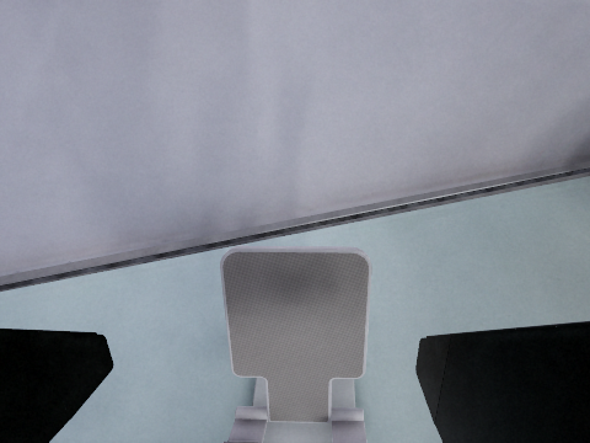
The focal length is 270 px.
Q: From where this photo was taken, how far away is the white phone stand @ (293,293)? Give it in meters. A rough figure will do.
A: Depth: 0.12 meters.
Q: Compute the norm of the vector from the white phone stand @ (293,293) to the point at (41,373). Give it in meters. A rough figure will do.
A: Around 0.08 meters, point to point.
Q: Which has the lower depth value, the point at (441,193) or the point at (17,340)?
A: The point at (17,340) is nearer.
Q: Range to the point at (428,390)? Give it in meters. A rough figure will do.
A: Close to 0.06 meters.
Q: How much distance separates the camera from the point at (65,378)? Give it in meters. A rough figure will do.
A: Around 0.07 meters.
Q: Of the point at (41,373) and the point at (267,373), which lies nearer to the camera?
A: Pretty sure it's the point at (41,373).
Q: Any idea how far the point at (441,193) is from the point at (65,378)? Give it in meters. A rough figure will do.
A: Approximately 0.34 meters.
